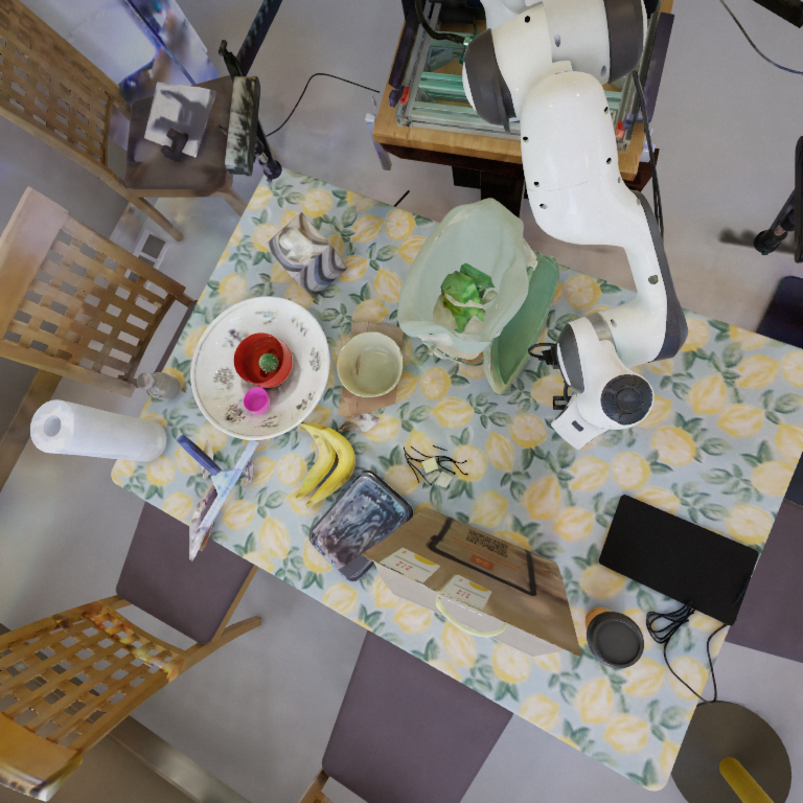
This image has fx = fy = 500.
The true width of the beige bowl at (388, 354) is 147 mm.
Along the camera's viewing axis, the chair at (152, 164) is 1729 mm out.
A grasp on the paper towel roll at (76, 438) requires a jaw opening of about 98 mm.
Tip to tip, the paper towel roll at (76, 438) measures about 282 mm.
